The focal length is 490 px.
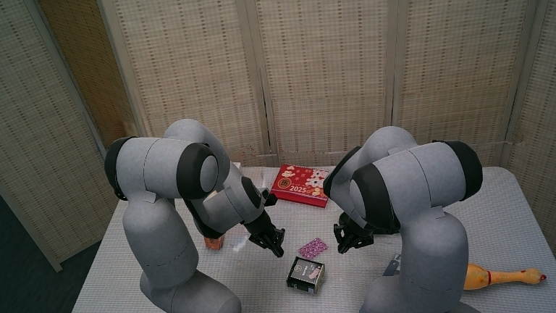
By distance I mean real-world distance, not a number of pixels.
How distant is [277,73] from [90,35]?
0.719 metres

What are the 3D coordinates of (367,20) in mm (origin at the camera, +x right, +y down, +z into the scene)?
(313, -475, 1730)

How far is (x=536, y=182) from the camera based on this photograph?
213.2 centimetres

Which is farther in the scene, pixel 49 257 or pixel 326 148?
pixel 49 257

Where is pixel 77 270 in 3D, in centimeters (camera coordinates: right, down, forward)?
(-105.7, 60.0, 259.8)

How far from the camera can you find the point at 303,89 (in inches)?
75.54

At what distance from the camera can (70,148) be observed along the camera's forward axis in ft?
7.678

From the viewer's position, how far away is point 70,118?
2.273 meters

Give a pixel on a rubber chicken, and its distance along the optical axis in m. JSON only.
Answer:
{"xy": [480, 278], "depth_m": 1.385}

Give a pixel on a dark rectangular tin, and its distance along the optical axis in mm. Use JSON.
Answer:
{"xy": [305, 274], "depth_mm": 1471}

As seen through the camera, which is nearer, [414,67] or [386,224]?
[386,224]

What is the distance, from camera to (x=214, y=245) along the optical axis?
1634 mm

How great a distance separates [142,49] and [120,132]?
59.2 centimetres

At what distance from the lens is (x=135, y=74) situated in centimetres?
180.9

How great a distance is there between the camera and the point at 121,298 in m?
1.532

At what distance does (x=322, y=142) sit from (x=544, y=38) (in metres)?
0.909

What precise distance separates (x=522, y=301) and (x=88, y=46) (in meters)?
1.727

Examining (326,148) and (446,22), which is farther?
(326,148)

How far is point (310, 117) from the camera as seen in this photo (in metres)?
1.999
